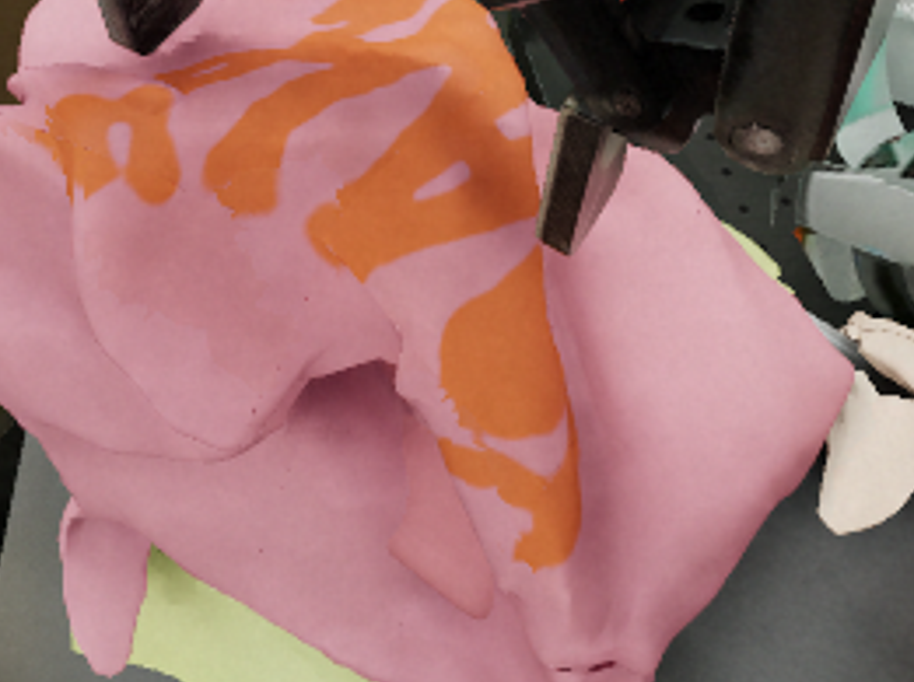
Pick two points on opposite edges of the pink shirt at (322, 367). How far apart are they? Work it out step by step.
Actual size ≈ 16.2 cm
Edge pixels: (8, 104), (663, 653)
Size in pixels = √((663 − 8)² + (653 − 104)²) = 855 px
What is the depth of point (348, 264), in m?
0.177
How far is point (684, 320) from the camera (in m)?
0.216
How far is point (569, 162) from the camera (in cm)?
15.4
